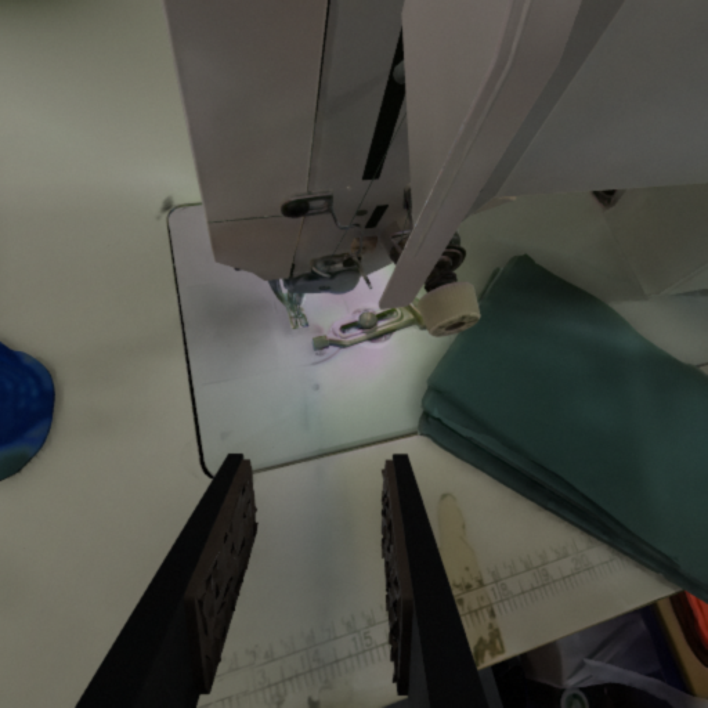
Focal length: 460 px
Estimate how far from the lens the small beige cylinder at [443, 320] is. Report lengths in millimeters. 151 millimeters
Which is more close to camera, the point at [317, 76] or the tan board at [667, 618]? the point at [317, 76]
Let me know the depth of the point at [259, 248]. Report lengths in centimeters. 16.3 centimeters
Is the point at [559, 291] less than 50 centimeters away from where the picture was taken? yes
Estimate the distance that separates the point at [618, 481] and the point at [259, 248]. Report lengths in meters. 0.240 meters
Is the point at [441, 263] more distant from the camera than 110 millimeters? yes
